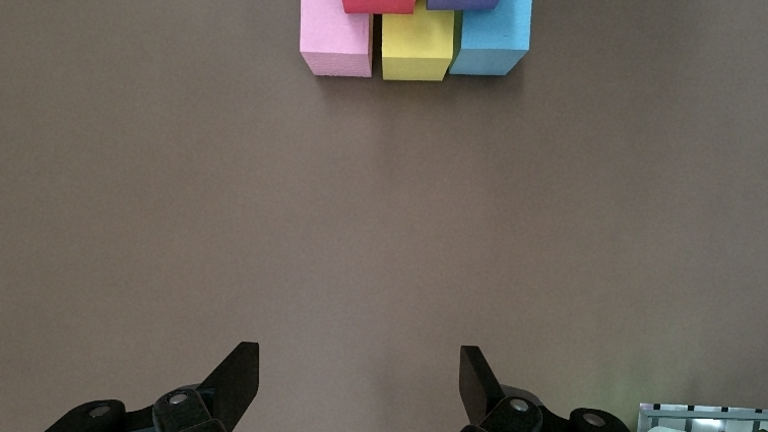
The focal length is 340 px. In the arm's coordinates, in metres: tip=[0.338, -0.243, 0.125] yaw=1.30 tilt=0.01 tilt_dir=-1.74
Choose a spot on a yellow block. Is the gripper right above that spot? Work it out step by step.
Yellow block: at (403, 51)
Spot straight below the gripper: (377, 259)
Gap right in the picture: about 0.021 m
Gap up in the picture: about 0.199 m
Picture right, in the arm's axes = (cos(yaw), sin(yaw)) = (cos(1.30), sin(1.30)) = (0.267, 0.964)
Picture up, in the arm's axes = (-sin(yaw), cos(yaw)) = (-0.964, 0.267)
Move = gap right * picture right + gap up * picture up = 0.021 * (0.267, 0.964) + 0.199 * (-0.964, 0.267) = (-0.186, 0.073) m
Target = tip + move = (0.338, -0.243) + (-0.186, 0.073) = (0.152, -0.170) m
Length of the move = sqrt((-0.186)^2 + 0.073^2) = 0.200 m
Lined up (within 0.02 m)? 0.200 >= 0.02, so no
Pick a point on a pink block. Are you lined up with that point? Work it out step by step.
Pink block: at (348, 42)
Spot straight below the gripper: (377, 259)
Gap right in the picture: about -0.028 m
Gap up in the picture: about 0.205 m
Picture right, in the arm's axes = (cos(yaw), sin(yaw)) = (cos(1.30), sin(1.30)) = (0.267, 0.964)
Picture up, in the arm's axes = (-sin(yaw), cos(yaw)) = (-0.964, 0.267)
Move = gap right * picture right + gap up * picture up = -0.028 * (0.267, 0.964) + 0.205 * (-0.964, 0.267) = (-0.205, 0.028) m
Target = tip + move = (0.338, -0.243) + (-0.205, 0.028) = (0.133, -0.215) m
Length of the move = sqrt((-0.205)^2 + 0.028^2) = 0.207 m
Lined up (within 0.02 m)? 0.207 >= 0.02, so no
